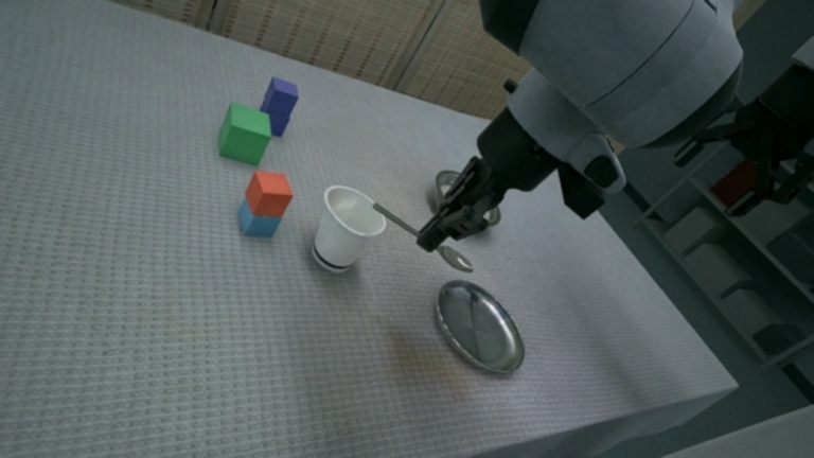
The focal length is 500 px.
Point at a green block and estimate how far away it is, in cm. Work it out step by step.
Position in the image: (236, 139)
Edges: (236, 161), (253, 109)
Apparent span = √((253 − 236)² + (161 − 109)²) = 55 px
Real span ≈ 7.3 cm
Distance = focal length × real span ÷ apparent span = 500 × 7.3 ÷ 55 = 66.4 cm
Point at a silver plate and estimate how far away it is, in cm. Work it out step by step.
Position in the image: (474, 316)
Edges: (440, 288), (519, 366)
Apparent span = √((519 − 440)² + (366 − 288)²) = 111 px
Real span ≈ 14.2 cm
Distance = focal length × real span ÷ apparent span = 500 × 14.2 ÷ 111 = 64.0 cm
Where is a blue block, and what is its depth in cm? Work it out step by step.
Position in the image: (262, 223)
Edges: (238, 212), (274, 232)
Apparent span = √((274 − 238)² + (232 − 212)²) = 41 px
Real span ≈ 4.8 cm
Distance = focal length × real span ÷ apparent span = 500 × 4.8 ÷ 41 = 58.5 cm
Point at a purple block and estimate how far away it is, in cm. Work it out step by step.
Position in the image: (286, 92)
Edges: (275, 112), (286, 81)
Apparent span = √((286 − 275)² + (112 − 81)²) = 33 px
Real span ≈ 4.7 cm
Distance = focal length × real span ÷ apparent span = 500 × 4.7 ÷ 33 = 71.2 cm
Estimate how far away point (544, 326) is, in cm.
76.7
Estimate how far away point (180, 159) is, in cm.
59.8
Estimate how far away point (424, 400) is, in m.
0.54
